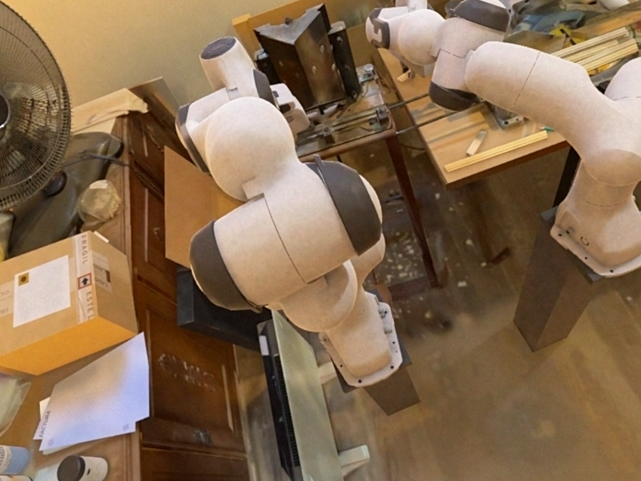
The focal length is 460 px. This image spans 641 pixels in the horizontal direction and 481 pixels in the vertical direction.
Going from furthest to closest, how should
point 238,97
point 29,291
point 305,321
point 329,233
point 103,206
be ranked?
point 103,206, point 29,291, point 238,97, point 305,321, point 329,233

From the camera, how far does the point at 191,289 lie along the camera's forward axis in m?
1.640

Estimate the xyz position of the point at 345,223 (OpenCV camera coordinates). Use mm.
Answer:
(25, -17, 459)

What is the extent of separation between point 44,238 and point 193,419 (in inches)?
29.53

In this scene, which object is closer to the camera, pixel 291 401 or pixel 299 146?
pixel 299 146

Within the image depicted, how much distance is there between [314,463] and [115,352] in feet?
2.178

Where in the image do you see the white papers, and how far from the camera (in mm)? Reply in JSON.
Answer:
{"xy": [91, 395], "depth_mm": 1202}

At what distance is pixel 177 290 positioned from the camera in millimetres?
1660

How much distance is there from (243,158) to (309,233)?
0.108 metres

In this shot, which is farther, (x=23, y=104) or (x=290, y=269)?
(x=23, y=104)

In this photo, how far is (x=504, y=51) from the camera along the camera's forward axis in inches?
31.81

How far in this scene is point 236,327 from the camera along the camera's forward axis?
1784mm

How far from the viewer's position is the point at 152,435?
4.053 feet

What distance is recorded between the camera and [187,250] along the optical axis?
1.692 m

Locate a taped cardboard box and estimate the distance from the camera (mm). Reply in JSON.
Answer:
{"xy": [50, 292], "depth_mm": 1208}

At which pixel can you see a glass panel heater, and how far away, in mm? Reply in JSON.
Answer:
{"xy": [299, 383], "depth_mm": 1523}

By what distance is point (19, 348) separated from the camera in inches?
45.21

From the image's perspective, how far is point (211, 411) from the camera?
1.613 meters

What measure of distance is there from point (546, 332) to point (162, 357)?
128.1 centimetres

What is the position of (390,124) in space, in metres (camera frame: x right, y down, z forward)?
(0.186, -0.309, 1.220)
